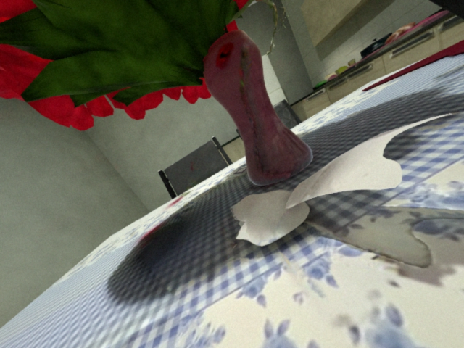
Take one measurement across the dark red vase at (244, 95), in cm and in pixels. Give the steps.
Real span ≈ 23.6 cm
Edges: (216, 40), (287, 178)
Span in the image = √((287 − 216)² + (178 − 40)²) = 155 px
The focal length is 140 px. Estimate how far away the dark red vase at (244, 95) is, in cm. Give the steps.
Depth = focal length × real span / span in the image = 140 × 23.6 / 155 = 21.3 cm
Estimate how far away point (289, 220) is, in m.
0.123
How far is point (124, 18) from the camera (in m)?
0.149
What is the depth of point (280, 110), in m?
0.849
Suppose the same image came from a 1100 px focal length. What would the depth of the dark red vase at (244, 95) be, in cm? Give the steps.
Depth = focal length × real span / span in the image = 1100 × 23.6 / 155 = 167.5 cm
